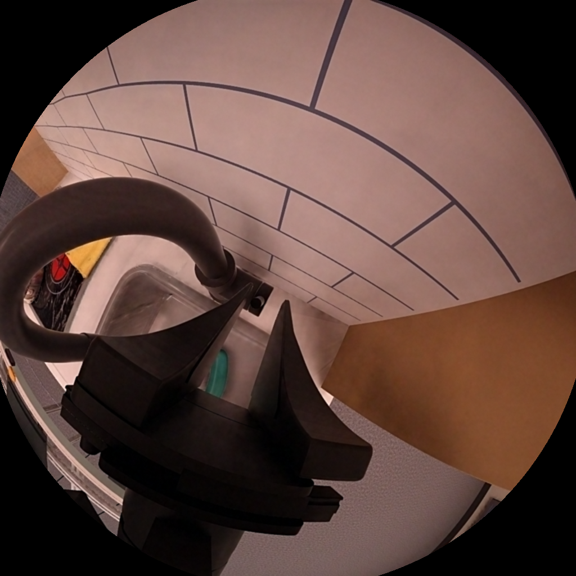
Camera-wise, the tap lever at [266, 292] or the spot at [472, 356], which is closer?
the spot at [472, 356]
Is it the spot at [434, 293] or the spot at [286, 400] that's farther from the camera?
the spot at [434, 293]
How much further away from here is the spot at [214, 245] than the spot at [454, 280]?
3.1 cm
